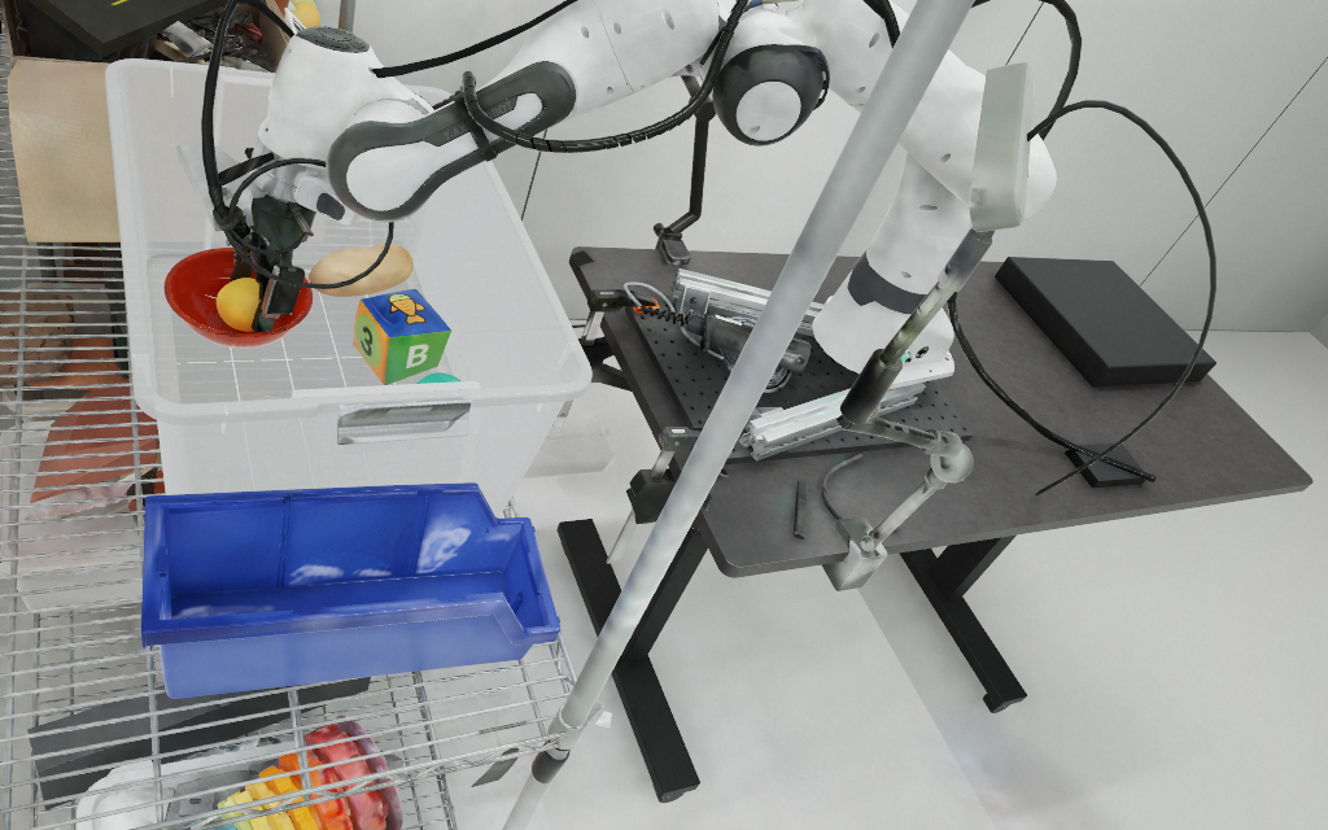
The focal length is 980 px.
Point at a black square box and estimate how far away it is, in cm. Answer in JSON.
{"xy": [1149, 339], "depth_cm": 175.5}
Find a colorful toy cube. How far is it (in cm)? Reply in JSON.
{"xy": [391, 333], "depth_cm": 113.9}
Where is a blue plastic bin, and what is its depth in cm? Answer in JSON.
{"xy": [247, 555], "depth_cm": 91.7}
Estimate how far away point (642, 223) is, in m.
2.400
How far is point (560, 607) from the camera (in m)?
1.921
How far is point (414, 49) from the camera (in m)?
1.880
